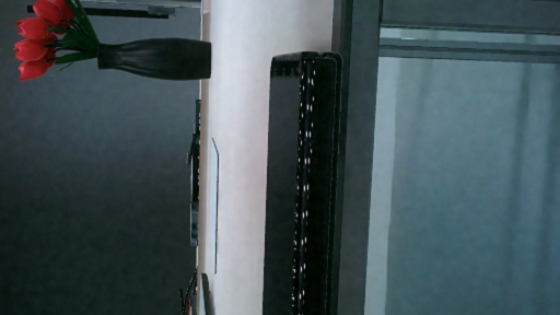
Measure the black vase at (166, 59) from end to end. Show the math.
True size ≈ 19.9 cm
Endpoints: (97, 59), (211, 59)
Size in pixels = 211 - 97 = 114 px
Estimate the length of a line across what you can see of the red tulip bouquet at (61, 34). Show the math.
True size ≈ 13.3 cm
Endpoints: (15, 44), (92, 28)
Size in pixels = √((92 - 15)² + (44 - 28)²) = 79 px
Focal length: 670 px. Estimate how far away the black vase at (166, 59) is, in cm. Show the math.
Depth = focal length × true size / size in pixels = 670 × 19.9 / 114 = 117.0 cm
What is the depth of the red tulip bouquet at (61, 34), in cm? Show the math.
Depth = focal length × true size / size in pixels = 670 × 13.3 / 79 = 112.8 cm
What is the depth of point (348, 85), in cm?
35.1
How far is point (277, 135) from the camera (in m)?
0.233
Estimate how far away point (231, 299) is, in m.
0.615
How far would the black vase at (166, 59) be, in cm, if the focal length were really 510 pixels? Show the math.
Depth = focal length × true size / size in pixels = 510 × 19.9 / 114 = 89.0 cm
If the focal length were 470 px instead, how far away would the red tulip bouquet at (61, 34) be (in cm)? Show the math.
Depth = focal length × true size / size in pixels = 470 × 13.3 / 79 = 79.1 cm
